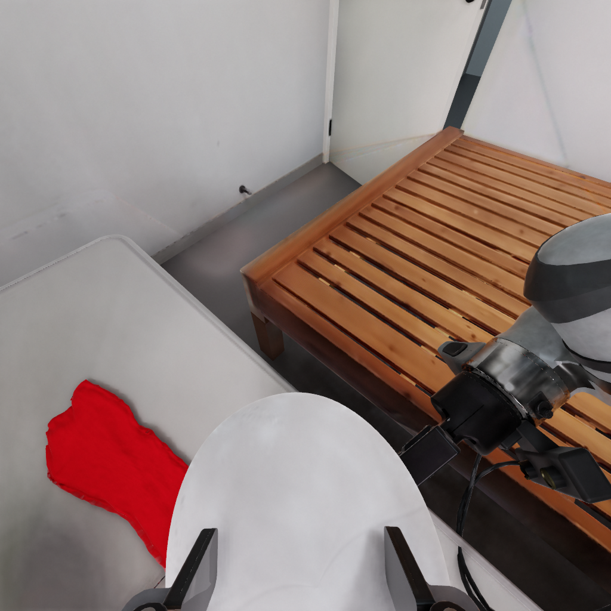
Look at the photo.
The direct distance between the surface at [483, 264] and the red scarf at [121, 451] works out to 39.2 inches.
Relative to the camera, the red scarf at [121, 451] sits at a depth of 15.2 inches.
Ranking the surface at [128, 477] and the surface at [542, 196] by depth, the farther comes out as the surface at [542, 196].
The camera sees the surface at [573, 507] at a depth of 21.0 inches.
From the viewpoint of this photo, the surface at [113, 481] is 14.5 inches away.
